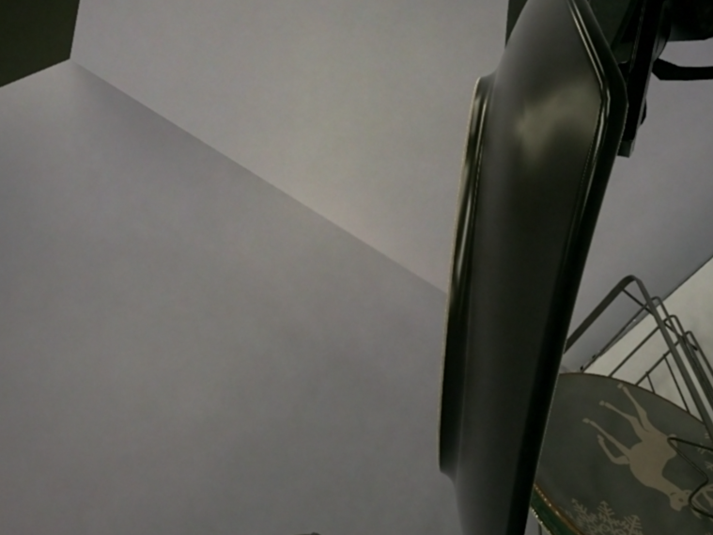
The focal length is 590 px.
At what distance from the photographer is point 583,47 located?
90 mm

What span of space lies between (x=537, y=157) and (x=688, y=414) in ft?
1.693

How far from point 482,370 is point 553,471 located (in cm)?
36.4

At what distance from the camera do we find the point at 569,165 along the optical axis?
0.088 metres

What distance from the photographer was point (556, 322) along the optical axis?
9.0 cm

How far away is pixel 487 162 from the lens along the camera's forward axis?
12.6cm

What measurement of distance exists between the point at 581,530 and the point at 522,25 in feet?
1.159

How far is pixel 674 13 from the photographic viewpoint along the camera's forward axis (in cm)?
34.9

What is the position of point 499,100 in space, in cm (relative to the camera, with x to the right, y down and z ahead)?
(3.2, -3.8, 12.9)

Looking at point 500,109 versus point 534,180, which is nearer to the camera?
point 534,180

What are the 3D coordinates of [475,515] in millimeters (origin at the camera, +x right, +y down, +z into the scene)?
(27, 56, 131)

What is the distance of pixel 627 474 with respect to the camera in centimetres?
45.4

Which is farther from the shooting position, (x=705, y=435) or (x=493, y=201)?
(x=705, y=435)

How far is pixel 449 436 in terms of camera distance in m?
0.146

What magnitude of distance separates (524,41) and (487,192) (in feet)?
0.109

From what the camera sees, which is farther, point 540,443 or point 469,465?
point 469,465

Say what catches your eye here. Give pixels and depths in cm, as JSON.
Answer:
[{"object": "dark square plate", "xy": [510, 265], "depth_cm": 10.4}]

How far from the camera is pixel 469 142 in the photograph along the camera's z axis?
0.141 meters
